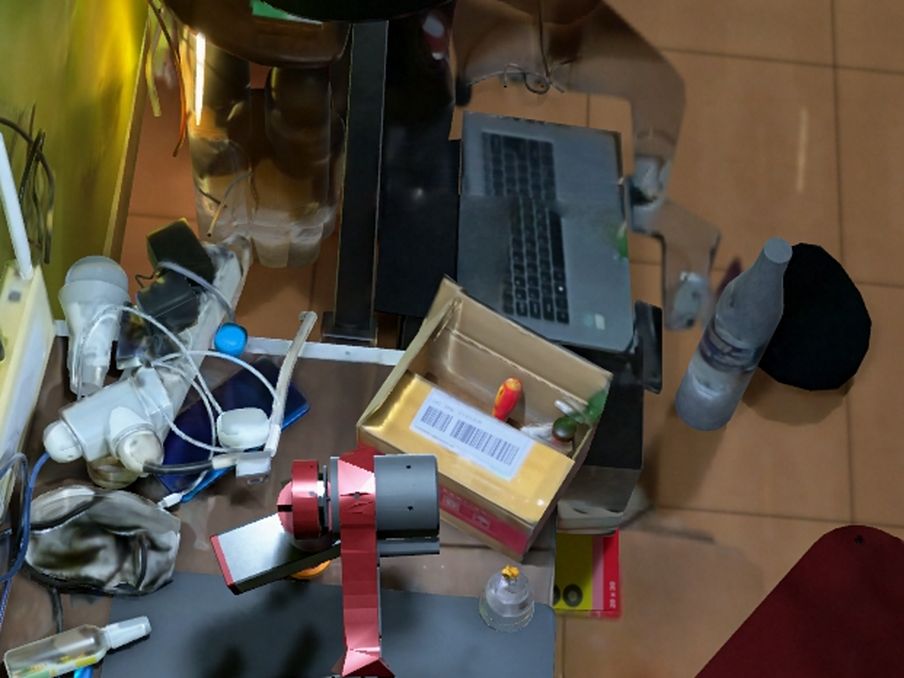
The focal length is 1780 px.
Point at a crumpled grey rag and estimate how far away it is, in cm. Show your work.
Location: (127, 550)
Endpoints: (96, 589), (109, 489)
Size in the image = √((109 - 96)² + (589 - 489)²) = 101 px
Actual size ≈ 9.1 cm
Depth = focal length × actual size / size in the image = 1780 × 9.1 / 101 = 160.4 cm
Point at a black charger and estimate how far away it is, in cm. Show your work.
Location: (173, 314)
Endpoints: (154, 282), (184, 329)
Size in the image = √((184 - 154)² + (329 - 282)²) = 56 px
Actual size ≈ 5.5 cm
Depth = focal length × actual size / size in the image = 1780 × 5.5 / 56 = 174.8 cm
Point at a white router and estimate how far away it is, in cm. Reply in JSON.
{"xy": [13, 379], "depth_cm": 157.7}
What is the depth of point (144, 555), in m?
1.591
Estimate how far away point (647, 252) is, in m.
2.663
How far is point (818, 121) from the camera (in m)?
2.794
